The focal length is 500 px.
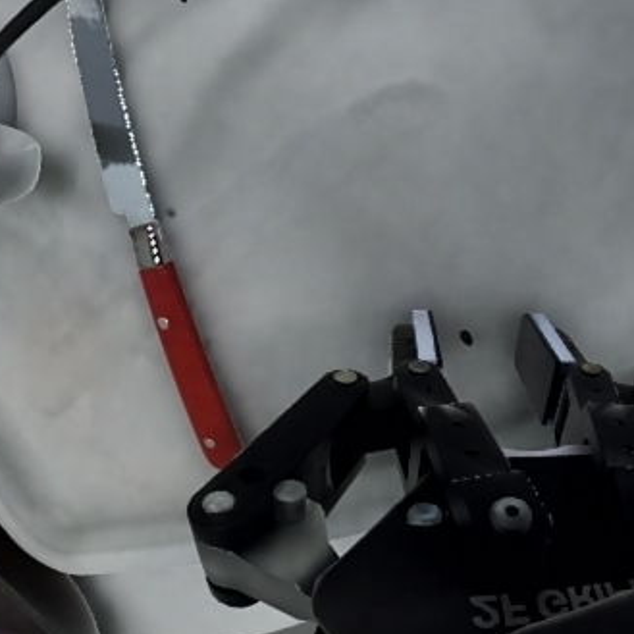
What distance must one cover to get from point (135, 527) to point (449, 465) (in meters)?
0.188

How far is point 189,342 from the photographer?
171 millimetres

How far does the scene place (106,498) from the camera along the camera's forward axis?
22.4cm

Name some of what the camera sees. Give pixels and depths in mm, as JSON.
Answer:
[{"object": "knife", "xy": [207, 399], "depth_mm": 178}]

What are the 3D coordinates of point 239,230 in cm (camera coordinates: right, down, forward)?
(-2.6, -2.8, 16.3)

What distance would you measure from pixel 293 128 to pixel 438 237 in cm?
5.8

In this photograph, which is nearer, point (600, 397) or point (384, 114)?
point (600, 397)

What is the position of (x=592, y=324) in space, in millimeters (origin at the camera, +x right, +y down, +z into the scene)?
(99, 4, 161)

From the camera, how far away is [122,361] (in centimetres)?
19.0

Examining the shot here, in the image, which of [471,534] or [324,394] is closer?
[471,534]

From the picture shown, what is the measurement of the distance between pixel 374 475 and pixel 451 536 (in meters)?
0.115

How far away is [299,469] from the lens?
0.094m

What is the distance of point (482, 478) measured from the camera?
0.248 ft

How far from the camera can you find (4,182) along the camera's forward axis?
11.6 cm

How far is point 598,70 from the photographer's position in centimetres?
12.7

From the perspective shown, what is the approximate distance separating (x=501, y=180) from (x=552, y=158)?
18 millimetres

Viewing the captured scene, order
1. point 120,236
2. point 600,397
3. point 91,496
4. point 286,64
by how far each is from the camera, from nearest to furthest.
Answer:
point 600,397 < point 286,64 < point 120,236 < point 91,496

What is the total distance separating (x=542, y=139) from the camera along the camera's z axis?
0.457ft
